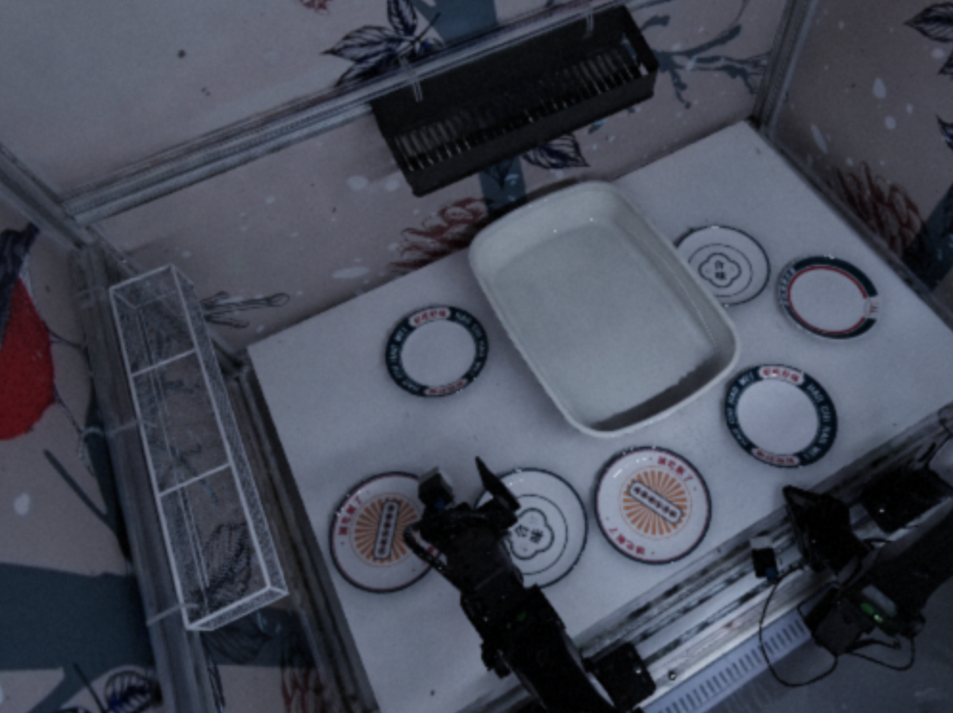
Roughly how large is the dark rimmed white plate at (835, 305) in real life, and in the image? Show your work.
Real span ≈ 18.2 cm
Edge pixels: (778, 298), (882, 298)
Apparent span = 882 - 778 = 104 px
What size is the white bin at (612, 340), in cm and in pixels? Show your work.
Real span ≈ 45.9 cm
Edge pixels: (534, 199), (675, 411)
Apparent span = √((675 - 534)² + (411 - 199)²) = 255 px
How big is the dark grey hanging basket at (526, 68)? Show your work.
Real span ≈ 40.7 cm
Edge pixels: (391, 152), (648, 42)
Apparent span = √((648 - 391)² + (152 - 42)²) = 280 px
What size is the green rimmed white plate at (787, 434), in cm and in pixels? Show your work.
Real span ≈ 17.9 cm
Edge pixels: (740, 374), (822, 456)
Apparent span = √((822 - 740)² + (456 - 374)²) = 116 px
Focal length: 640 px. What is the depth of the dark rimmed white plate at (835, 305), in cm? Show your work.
Distance = focal length · real span / apparent span = 640 · 18.2 / 104 = 112.0 cm
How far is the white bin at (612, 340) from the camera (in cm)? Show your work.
Distance = focal length · real span / apparent span = 640 · 45.9 / 255 = 115.2 cm
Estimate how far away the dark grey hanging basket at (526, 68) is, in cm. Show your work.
Distance = focal length · real span / apparent span = 640 · 40.7 / 280 = 93.0 cm
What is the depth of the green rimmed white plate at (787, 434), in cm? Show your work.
Distance = focal length · real span / apparent span = 640 · 17.9 / 116 = 98.8 cm
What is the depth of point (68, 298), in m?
0.758
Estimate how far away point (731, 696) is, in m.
0.866
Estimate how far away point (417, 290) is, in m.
1.191
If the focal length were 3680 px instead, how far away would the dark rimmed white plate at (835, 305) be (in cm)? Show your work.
Distance = focal length · real span / apparent span = 3680 · 18.2 / 104 = 644.0 cm
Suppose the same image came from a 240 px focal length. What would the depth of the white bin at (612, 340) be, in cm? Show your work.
Distance = focal length · real span / apparent span = 240 · 45.9 / 255 = 43.2 cm
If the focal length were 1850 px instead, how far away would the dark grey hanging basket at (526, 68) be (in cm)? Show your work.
Distance = focal length · real span / apparent span = 1850 · 40.7 / 280 = 268.9 cm
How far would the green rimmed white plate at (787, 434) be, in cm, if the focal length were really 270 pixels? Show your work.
Distance = focal length · real span / apparent span = 270 · 17.9 / 116 = 41.7 cm
